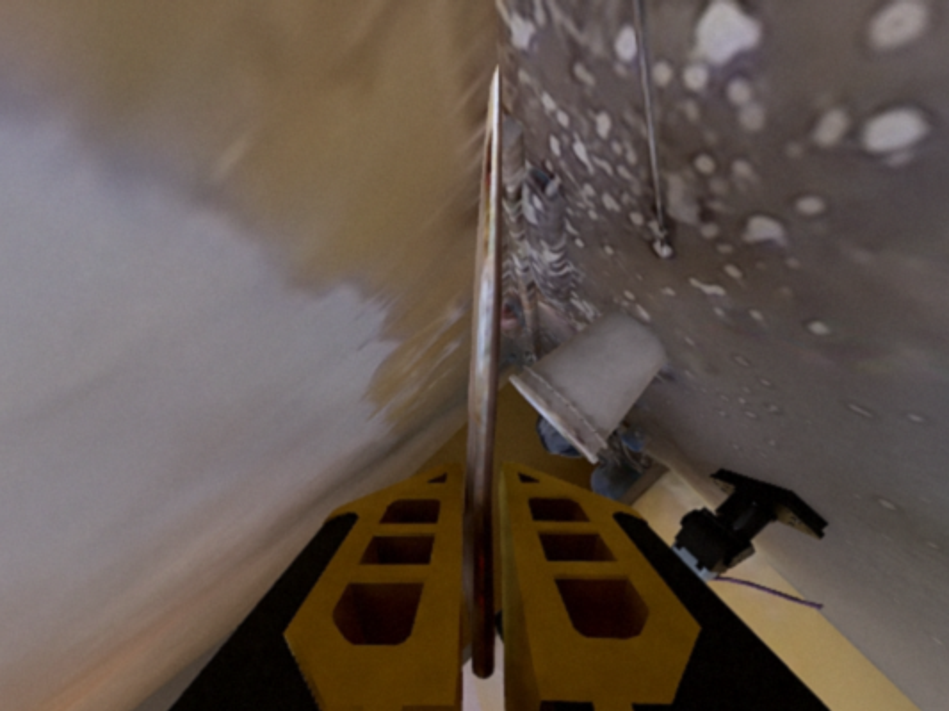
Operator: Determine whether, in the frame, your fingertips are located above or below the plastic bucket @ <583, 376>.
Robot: below
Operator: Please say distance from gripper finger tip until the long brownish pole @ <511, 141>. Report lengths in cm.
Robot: ~37.0 cm
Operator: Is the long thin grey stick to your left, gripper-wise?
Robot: no
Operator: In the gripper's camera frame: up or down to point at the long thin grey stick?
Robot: up
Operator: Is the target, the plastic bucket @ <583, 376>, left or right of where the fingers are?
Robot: right
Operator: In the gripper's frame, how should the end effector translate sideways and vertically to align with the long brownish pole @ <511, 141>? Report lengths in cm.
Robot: right 3.8 cm and up 12.3 cm
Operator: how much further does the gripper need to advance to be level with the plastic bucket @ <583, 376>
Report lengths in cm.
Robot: ~33.2 cm
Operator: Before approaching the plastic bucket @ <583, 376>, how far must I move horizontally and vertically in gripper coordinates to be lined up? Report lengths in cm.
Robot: right 15.1 cm and down 15.6 cm
